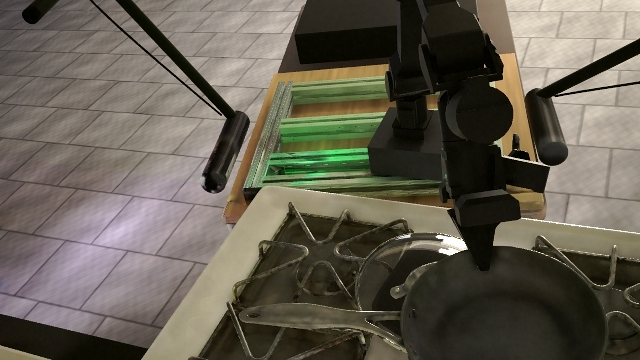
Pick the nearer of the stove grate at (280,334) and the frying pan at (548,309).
frying pan
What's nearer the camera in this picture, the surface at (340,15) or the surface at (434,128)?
surface at (434,128)
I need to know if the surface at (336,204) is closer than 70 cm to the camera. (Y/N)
N
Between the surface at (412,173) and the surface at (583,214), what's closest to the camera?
surface at (412,173)
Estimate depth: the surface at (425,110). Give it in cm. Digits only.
121
